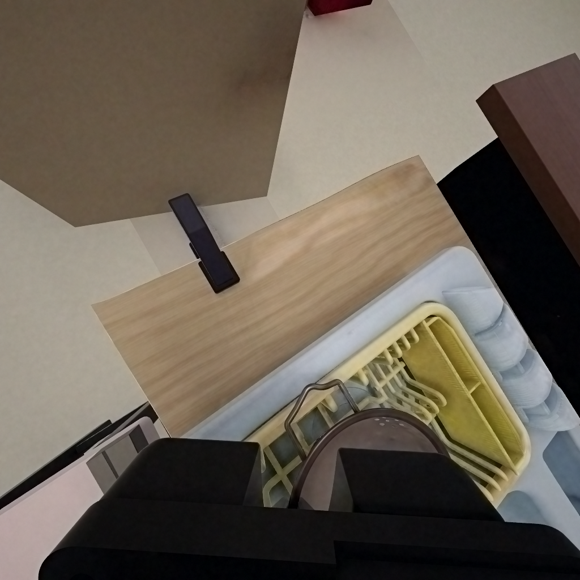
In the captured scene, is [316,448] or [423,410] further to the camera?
[423,410]

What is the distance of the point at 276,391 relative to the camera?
134 mm

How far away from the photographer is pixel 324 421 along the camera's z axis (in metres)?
0.192

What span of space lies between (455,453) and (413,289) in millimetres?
140

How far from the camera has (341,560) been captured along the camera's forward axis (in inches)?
0.98

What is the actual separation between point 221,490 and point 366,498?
0.019 metres

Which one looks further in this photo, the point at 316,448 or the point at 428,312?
the point at 428,312

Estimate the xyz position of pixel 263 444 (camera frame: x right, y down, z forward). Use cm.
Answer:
(-1.4, 8.2, 12.3)

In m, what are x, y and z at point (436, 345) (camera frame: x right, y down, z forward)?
(0.100, 0.038, 0.159)

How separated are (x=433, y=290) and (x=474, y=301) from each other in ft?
0.085

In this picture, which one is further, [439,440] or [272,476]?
[272,476]

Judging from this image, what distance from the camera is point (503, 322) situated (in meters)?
0.159

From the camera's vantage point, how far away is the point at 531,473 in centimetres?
16.6

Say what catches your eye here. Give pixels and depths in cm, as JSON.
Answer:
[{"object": "yellow dish drainer", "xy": [459, 370], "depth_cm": 17.1}]

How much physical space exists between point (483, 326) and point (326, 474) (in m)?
0.145

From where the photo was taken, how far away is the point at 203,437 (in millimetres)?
122

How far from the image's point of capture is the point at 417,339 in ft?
0.510

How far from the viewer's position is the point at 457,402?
167 mm
